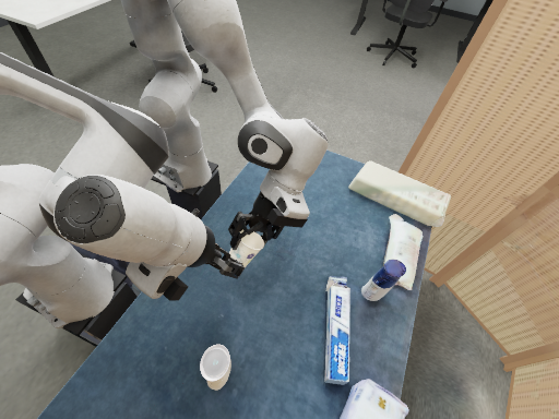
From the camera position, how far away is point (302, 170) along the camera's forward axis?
59.0cm

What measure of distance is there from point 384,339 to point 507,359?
3.964 feet

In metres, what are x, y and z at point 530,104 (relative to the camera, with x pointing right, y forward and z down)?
(0.798, 0.921, -0.336)

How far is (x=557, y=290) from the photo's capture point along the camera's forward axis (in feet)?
3.81

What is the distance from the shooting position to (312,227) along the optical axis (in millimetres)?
971

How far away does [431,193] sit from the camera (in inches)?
39.92

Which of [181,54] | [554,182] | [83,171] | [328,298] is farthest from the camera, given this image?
[554,182]

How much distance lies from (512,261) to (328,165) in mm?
940

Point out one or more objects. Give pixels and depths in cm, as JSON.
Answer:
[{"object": "cream rectangular package", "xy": [427, 211], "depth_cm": 97.4}]

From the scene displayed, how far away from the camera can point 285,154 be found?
0.57 m

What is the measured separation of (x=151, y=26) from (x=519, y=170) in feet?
4.17

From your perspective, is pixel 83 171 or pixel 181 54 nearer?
pixel 83 171

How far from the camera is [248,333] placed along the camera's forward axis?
2.466 ft

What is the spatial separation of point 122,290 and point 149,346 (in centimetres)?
18.3

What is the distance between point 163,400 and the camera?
2.132ft

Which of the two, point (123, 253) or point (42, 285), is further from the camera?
point (42, 285)

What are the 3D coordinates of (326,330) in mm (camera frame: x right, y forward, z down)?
(126, 765, 319)

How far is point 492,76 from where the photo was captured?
0.93 meters
